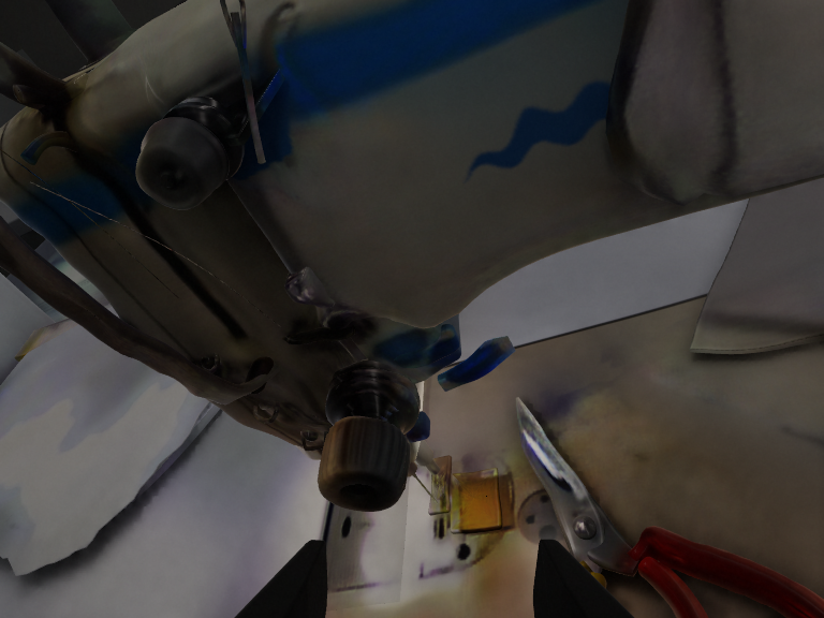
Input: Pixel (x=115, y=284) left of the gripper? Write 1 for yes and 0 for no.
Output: 1
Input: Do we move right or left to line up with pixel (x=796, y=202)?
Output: right
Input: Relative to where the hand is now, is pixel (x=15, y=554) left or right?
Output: left
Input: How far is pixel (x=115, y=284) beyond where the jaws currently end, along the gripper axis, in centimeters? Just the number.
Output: 6.2
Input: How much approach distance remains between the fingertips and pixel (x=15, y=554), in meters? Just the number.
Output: 0.208
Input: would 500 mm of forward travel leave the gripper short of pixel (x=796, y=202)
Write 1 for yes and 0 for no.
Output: 0
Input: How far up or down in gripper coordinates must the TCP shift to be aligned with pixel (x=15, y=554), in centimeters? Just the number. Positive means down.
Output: 20.0
